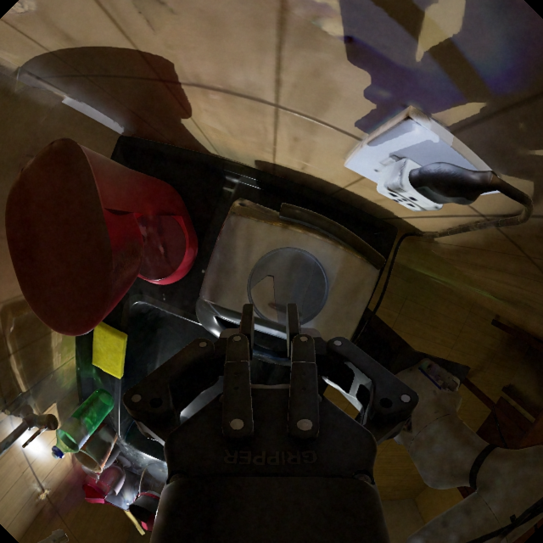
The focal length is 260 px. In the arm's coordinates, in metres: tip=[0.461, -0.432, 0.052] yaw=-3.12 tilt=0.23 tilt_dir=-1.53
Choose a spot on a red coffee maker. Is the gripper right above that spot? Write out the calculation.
Red coffee maker: at (97, 207)
Going straight down, the gripper lands at: (271, 277)
Offset right in the picture ≈ -0.130 m
Offset up in the picture ≈ 0.082 m
Picture right, in the arm's axes = (cos(yaw), sin(yaw)) = (cos(-3.12), sin(-3.12)) = (-1.000, -0.022)
Picture up, in the arm's axes = (-sin(yaw), cos(yaw)) = (0.022, -1.000)
Move = offset right × picture right + offset up × picture up = -0.130 × (-1.000, -0.022) + 0.082 × (0.022, -1.000) = (0.132, -0.079) m
Goal = tip + move = (0.461, -0.432) + (0.132, -0.079) = (0.593, -0.511) m
Length of the move = √(0.132² + (-0.079)²) = 0.154 m
Lined up (within 0.02 m)? 0.154 ≥ 0.02, so no
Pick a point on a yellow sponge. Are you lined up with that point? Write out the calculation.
Yellow sponge: at (113, 347)
Going straight down, the gripper lands at: (271, 277)
Offset right in the picture ≈ -0.315 m
Offset up in the picture ≈ -0.162 m
Picture right, in the arm's axes = (cos(yaw), sin(yaw)) = (cos(-3.12), sin(-3.12)) = (-1.000, -0.022)
Picture up, in the arm's axes = (-sin(yaw), cos(yaw)) = (0.022, -1.000)
Move = offset right × picture right + offset up × picture up = -0.315 × (-1.000, -0.022) + (-0.162) × (0.022, -1.000) = (0.311, 0.169) m
Goal = tip + move = (0.461, -0.432) + (0.311, 0.169) = (0.772, -0.263) m
Length of the move = √(0.311² + 0.169²) = 0.354 m
Lined up (within 0.02 m)? 0.354 ≥ 0.02, so no
